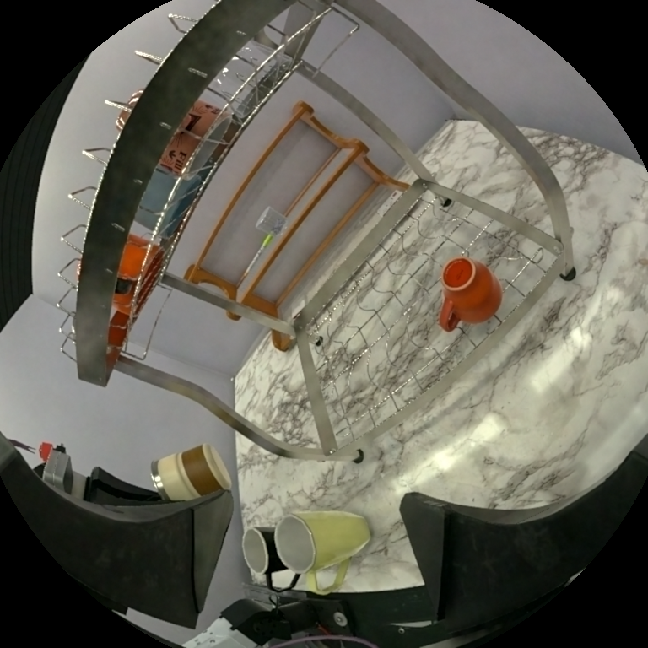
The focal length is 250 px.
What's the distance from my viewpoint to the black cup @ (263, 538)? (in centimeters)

25.2 centimetres or so.

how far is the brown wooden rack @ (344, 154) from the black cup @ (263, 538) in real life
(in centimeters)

It comes to 71.2 centimetres.

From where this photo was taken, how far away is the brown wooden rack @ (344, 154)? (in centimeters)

Around 44.4 centimetres.

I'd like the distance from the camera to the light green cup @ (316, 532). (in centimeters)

The camera is 20.6 centimetres from the light green cup @ (316, 532).

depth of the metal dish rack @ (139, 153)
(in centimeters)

Somewhere near 7.3 centimetres.

